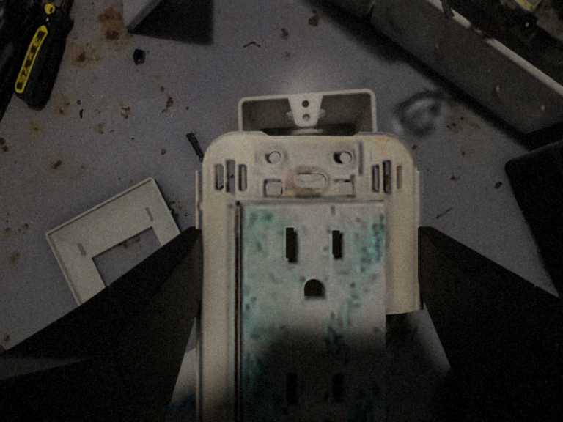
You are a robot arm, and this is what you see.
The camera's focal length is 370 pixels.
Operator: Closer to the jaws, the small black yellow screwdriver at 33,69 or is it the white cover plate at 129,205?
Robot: white cover plate
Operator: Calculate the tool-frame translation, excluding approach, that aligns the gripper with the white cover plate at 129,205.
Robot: 9.3 cm left and 3.9 cm down
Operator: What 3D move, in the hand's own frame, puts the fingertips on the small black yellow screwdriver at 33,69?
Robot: 14.3 cm left, 2.9 cm up and 12.3 cm forward
